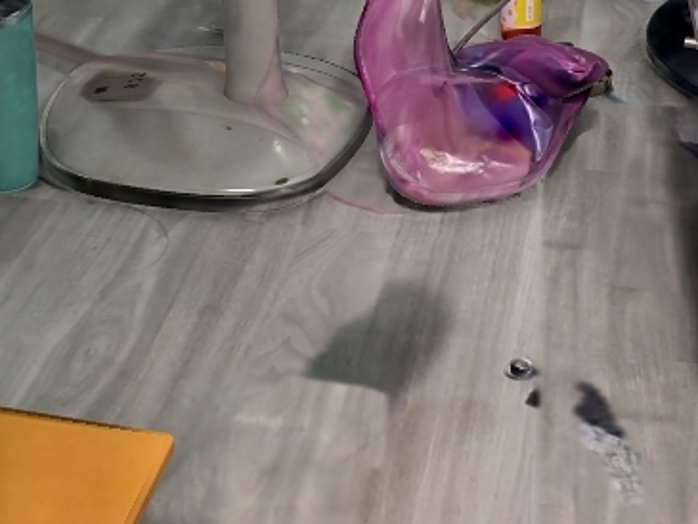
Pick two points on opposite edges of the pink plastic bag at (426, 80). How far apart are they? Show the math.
Physical size ≈ 23.4 cm
Edge pixels: (353, 37), (554, 157)
Size in pixels = √((554 - 353)² + (157 - 37)²) = 234 px
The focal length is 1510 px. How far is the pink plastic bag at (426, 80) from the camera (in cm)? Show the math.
Depth = focal length × physical size / size in pixels = 1510 × 23.4 / 234 = 151.0 cm
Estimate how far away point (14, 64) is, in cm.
147.6
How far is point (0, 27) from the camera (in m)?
1.452
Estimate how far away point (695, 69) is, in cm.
166.4
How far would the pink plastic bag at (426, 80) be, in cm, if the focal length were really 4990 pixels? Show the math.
Depth = focal length × physical size / size in pixels = 4990 × 23.4 / 234 = 499.0 cm
